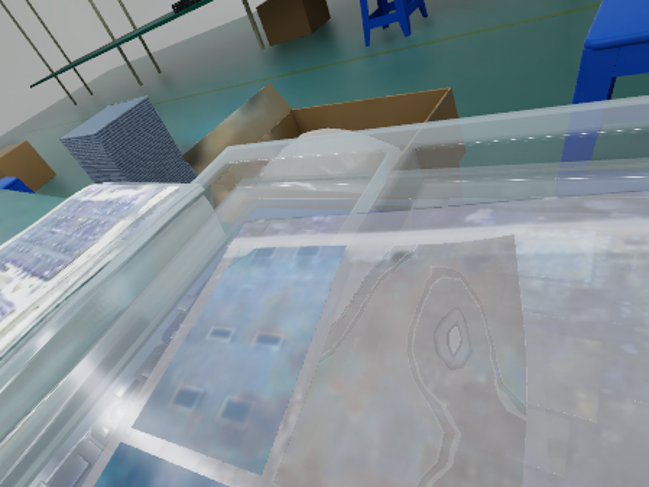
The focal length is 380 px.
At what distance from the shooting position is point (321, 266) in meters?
0.091

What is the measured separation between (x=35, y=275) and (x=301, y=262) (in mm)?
195

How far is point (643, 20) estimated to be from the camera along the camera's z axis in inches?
32.16

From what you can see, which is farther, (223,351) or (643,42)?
(643,42)

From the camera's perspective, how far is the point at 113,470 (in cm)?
6.5

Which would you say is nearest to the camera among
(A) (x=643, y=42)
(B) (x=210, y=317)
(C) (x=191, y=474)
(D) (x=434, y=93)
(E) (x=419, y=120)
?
(C) (x=191, y=474)

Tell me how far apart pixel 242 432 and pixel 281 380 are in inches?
0.45

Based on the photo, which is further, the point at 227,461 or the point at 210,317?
the point at 210,317

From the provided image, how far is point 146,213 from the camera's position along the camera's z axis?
226 mm

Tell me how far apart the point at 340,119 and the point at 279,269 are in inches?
45.53

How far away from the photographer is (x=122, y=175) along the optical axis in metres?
1.656

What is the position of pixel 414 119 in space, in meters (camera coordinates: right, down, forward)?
(0.229, -0.332, 1.071)

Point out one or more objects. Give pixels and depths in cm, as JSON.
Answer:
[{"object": "flat greyish rectangle", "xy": [399, 442], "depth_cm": 5.7}]

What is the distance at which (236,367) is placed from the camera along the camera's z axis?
75 millimetres

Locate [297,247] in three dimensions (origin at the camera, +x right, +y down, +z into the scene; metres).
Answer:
(-0.008, 0.001, 0.100)

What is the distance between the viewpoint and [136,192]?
255mm

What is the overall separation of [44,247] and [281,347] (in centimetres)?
23.7

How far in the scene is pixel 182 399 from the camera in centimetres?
7.3
